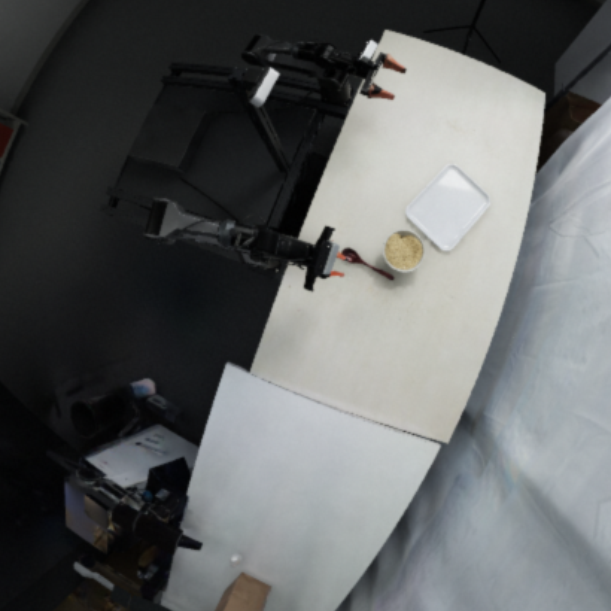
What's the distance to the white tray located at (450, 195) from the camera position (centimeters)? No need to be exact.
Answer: 96
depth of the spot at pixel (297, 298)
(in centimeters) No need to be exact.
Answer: 103
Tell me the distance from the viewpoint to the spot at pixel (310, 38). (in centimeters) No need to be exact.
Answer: 175
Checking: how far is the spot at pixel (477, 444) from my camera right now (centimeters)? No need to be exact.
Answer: 95
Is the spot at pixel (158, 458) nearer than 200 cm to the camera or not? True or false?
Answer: true
